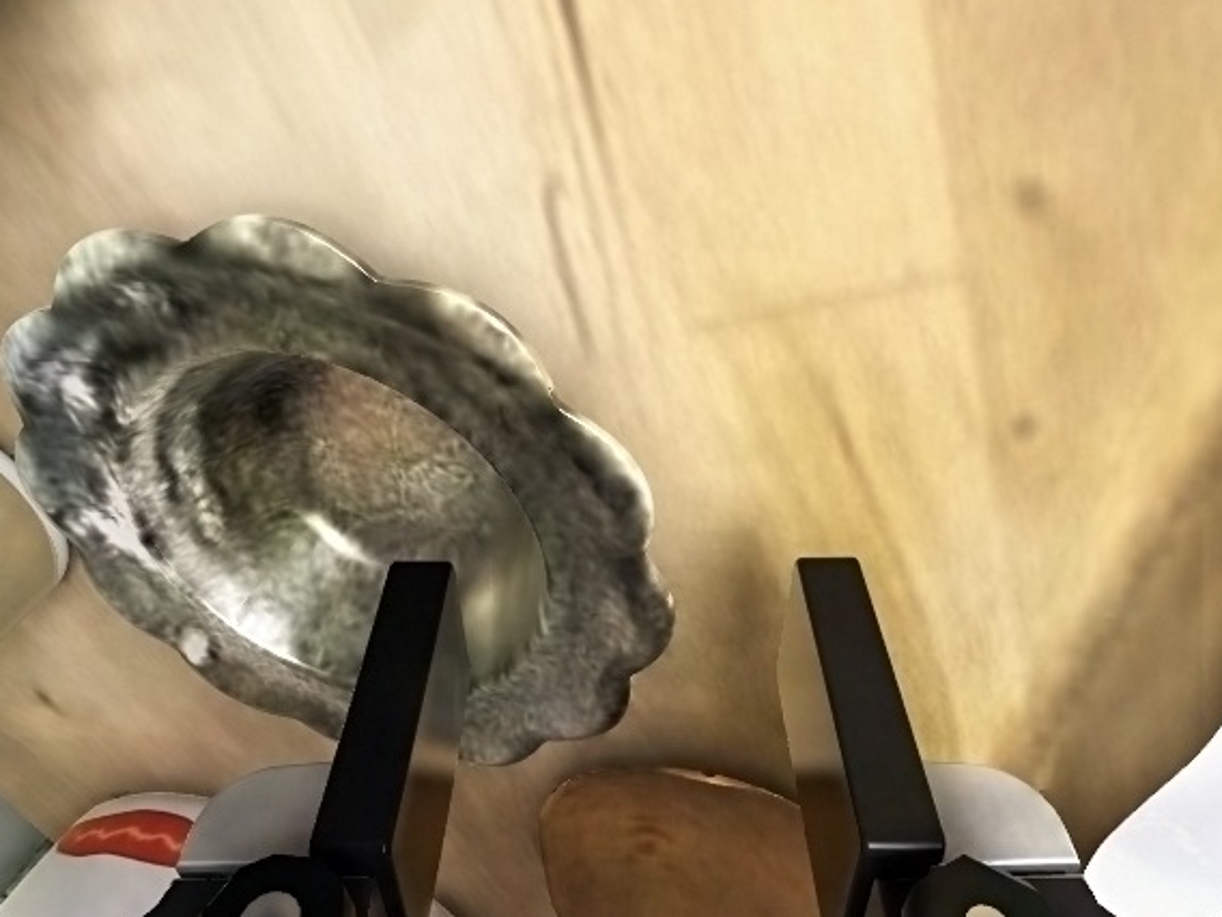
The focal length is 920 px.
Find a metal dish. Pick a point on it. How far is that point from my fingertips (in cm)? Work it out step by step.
Where the fingertips would meet: pixel (625, 606), depth ~ 11.4 cm
Metal dish: pixel (235, 373), depth ~ 12.4 cm
Forward = object depth - fingertip depth = 12.4 - 11.4 = 1.0 cm
Right of the fingertips ~ -5.3 cm
Down from the fingertips ~ -3.0 cm
Distance = sqrt(forward**2 + right**2 + down**2) = sqrt(1.0**2 + (-5.3)**2 + (-3.0)**2) = 6.2 cm
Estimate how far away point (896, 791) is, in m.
0.081
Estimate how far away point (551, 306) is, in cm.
12.0
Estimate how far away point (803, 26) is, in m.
0.093
